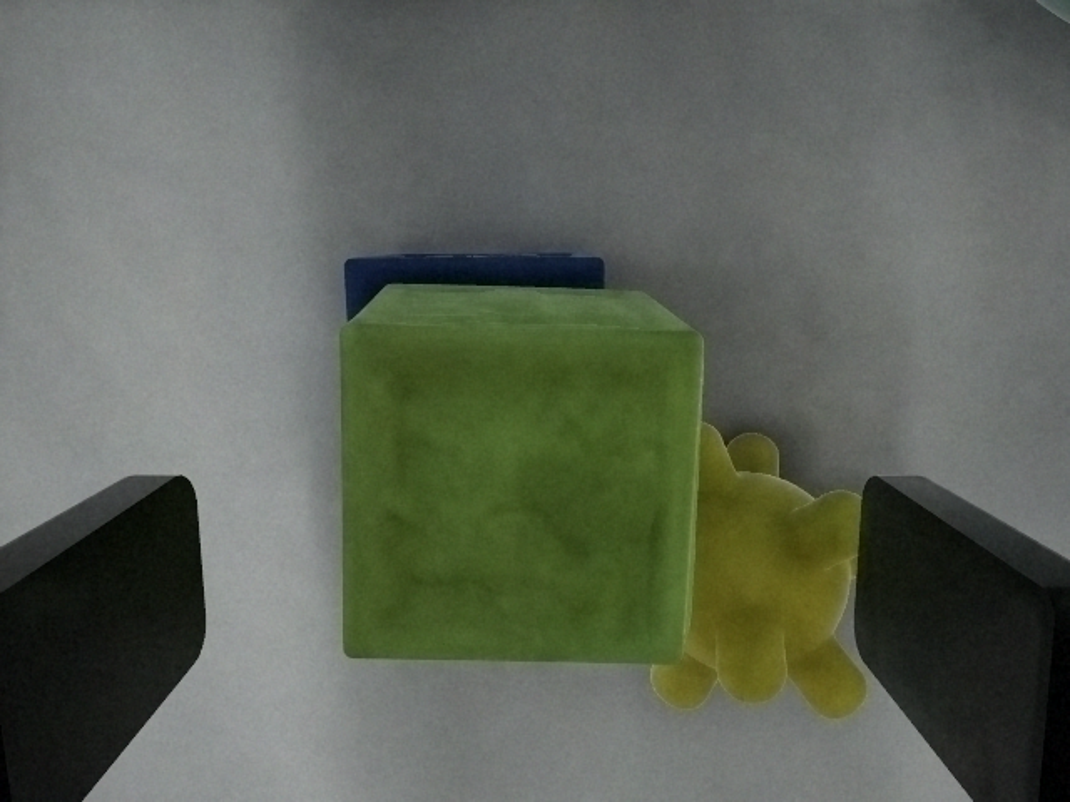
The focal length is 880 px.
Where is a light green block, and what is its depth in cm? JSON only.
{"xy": [452, 527], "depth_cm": 13.2}
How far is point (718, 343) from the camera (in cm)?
23.7
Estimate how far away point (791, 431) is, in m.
0.242
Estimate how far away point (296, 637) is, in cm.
25.2
